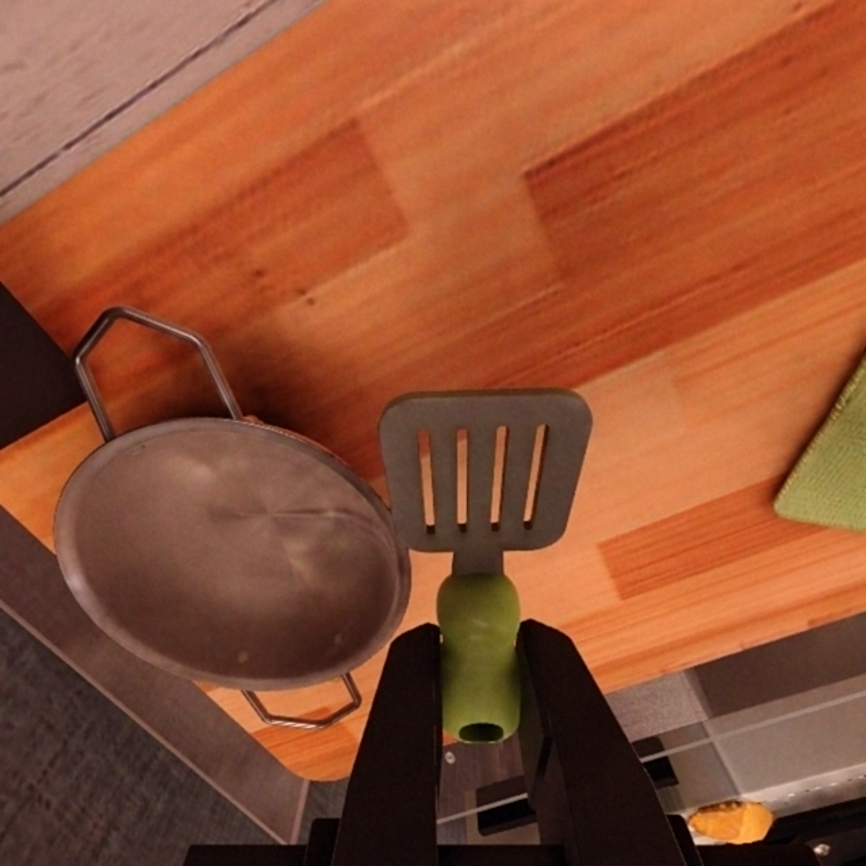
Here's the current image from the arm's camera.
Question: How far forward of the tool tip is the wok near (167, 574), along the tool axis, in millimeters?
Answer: 43 mm

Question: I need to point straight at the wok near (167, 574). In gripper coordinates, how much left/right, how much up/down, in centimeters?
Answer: Left: 10.1 cm, down: 1.8 cm

